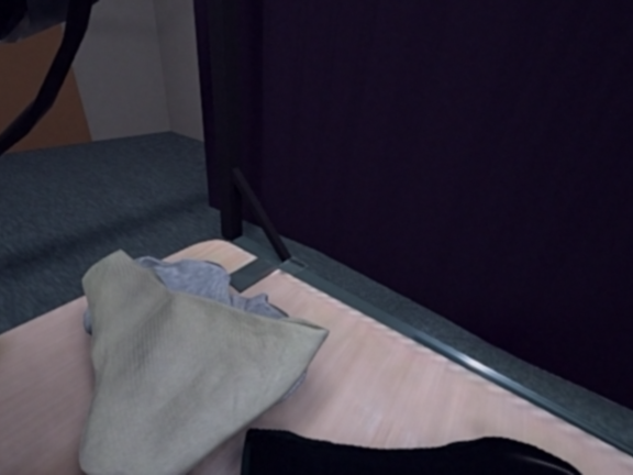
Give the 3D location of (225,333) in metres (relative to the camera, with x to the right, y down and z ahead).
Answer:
(-0.046, 0.047, 0.145)

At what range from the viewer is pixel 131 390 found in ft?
0.41

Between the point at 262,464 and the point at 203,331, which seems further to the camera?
the point at 203,331

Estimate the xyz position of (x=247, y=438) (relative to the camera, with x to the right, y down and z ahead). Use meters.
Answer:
(-0.028, 0.079, 0.117)

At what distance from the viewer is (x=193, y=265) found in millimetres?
204

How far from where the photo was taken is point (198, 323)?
5.83 inches

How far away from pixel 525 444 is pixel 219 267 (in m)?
0.19

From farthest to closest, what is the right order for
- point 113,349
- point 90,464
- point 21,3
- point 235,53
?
point 235,53 > point 113,349 > point 90,464 > point 21,3

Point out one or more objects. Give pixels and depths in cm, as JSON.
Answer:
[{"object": "pale olive-grey sock", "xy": [185, 380], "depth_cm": 13.0}]

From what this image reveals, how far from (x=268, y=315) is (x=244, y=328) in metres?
0.03

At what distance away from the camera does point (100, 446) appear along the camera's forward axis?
0.357 ft

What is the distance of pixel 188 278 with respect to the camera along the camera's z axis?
0.643ft

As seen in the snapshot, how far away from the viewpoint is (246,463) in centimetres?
11.0

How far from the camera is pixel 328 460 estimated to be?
0.12 m

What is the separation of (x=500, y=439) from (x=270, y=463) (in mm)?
107

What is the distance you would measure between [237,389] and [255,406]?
0.01 m

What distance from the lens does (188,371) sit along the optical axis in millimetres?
133

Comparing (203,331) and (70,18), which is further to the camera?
(203,331)
